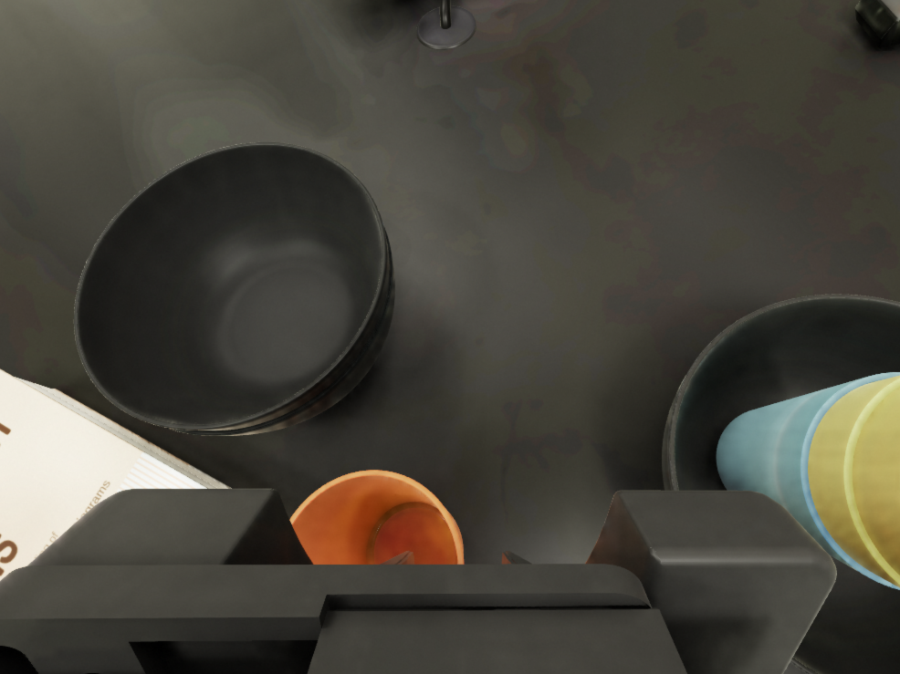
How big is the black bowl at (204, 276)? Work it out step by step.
Actual size ~ 17.3 cm
Opposite edges: (88, 375), (375, 203)
Apparent size = sqrt((375 - 88)**2 + (375 - 203)**2) = 335 px
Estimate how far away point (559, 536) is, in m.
0.24
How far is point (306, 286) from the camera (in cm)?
28.5
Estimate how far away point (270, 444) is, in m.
0.27
